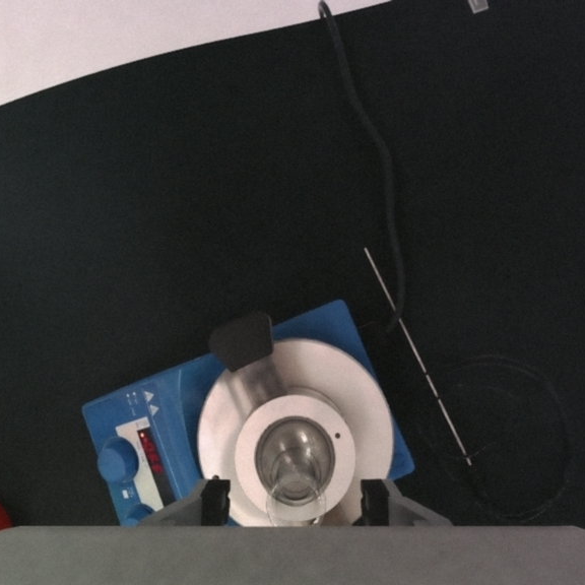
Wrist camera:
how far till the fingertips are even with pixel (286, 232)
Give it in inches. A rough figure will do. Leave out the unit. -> 6
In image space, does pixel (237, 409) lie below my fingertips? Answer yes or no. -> no
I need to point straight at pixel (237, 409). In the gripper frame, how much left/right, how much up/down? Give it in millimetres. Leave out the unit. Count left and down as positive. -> [43, -19]
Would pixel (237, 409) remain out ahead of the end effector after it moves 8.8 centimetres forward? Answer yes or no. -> no
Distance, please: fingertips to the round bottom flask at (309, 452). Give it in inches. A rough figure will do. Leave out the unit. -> 1
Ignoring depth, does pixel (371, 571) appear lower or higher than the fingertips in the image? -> lower
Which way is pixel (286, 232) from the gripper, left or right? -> left
